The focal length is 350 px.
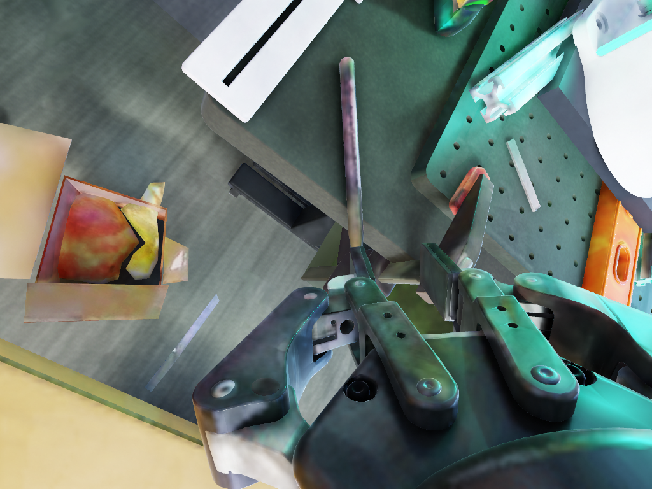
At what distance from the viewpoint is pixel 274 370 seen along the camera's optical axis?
0.089 m

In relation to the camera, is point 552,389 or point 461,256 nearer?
point 552,389

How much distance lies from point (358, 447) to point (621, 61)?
12.26 inches

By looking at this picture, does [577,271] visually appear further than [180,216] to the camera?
No

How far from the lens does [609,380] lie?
0.084 metres

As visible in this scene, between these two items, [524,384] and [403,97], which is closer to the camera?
[524,384]

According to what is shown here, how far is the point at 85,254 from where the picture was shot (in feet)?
2.507

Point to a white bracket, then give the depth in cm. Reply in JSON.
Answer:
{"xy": [291, 32], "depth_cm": 20.5}

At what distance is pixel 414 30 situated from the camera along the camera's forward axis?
0.255 metres

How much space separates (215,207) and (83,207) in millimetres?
308

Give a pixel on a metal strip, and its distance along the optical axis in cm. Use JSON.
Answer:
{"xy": [512, 151], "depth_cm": 26.5}

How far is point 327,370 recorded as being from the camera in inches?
42.94

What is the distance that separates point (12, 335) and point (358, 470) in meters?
0.999

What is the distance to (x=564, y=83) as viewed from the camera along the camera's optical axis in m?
0.250

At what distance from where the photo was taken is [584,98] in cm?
26.0

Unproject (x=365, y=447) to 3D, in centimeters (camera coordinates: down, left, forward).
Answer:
(4.1, -0.8, 7.1)

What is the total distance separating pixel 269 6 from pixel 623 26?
0.871 feet

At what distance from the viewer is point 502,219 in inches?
10.18

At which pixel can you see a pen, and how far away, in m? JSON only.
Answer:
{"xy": [353, 142], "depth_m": 0.213}

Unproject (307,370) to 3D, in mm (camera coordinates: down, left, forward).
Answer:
(41, 6, 116)
